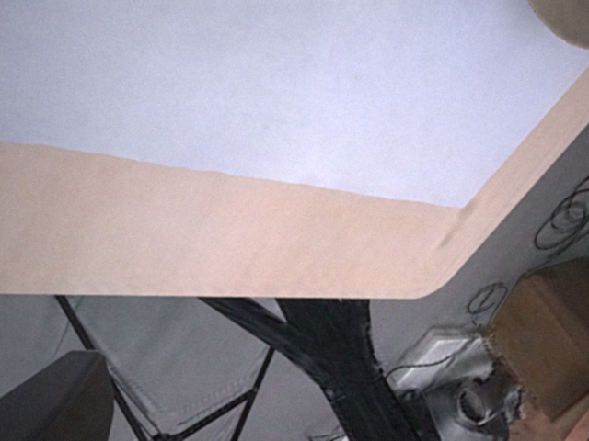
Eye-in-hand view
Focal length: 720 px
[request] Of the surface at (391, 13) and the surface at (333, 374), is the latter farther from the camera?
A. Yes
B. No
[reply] A.
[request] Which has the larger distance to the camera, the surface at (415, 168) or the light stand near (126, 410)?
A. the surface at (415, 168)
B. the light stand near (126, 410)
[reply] B.
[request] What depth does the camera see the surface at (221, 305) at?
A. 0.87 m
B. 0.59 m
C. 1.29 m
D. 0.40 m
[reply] C.
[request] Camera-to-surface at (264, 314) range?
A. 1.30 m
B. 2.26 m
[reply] A.
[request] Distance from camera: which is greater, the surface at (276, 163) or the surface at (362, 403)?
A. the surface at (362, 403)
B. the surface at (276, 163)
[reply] A.
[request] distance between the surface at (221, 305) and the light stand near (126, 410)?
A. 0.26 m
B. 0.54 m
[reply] A.
